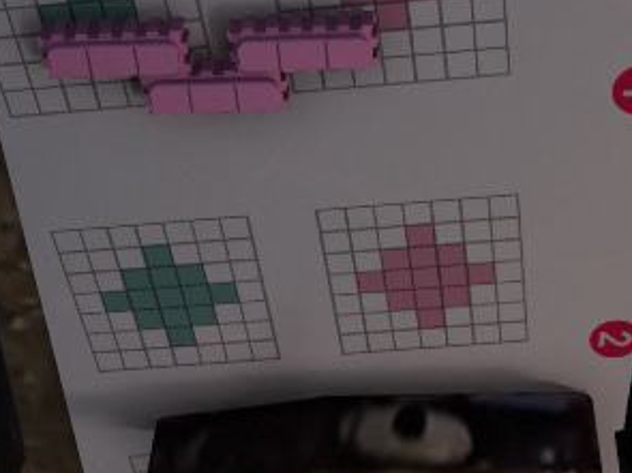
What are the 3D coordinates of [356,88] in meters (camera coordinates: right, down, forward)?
(0.006, -0.023, 0.225)

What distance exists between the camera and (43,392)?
0.906 feet

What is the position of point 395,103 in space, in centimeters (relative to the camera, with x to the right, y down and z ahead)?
(1.3, -2.1, 22.7)

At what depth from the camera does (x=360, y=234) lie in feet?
0.80

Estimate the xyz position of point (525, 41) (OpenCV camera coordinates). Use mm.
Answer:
(32, -30, 218)

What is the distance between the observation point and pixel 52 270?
9.97 inches

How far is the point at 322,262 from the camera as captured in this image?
24.9cm

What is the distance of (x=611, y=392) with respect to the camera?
266 mm

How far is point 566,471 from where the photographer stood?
0.825ft

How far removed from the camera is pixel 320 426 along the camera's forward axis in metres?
0.26

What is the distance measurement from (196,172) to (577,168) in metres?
0.06

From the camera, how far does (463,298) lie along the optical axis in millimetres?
252

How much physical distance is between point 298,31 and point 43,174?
0.05 meters

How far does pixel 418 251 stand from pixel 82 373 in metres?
0.07

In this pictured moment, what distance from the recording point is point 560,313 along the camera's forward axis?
0.832ft
